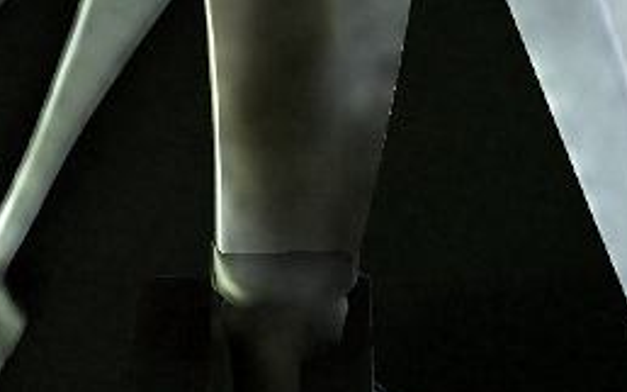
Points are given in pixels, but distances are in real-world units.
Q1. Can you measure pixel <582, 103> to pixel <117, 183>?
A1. 9.7 centimeters

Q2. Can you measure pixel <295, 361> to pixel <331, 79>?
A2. 3.1 centimeters

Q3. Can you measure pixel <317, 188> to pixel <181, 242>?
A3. 12.6 centimeters

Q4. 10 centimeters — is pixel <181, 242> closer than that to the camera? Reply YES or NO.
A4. NO

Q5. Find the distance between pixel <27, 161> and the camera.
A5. 20.9 centimeters

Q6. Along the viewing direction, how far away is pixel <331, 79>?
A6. 10.1 centimeters

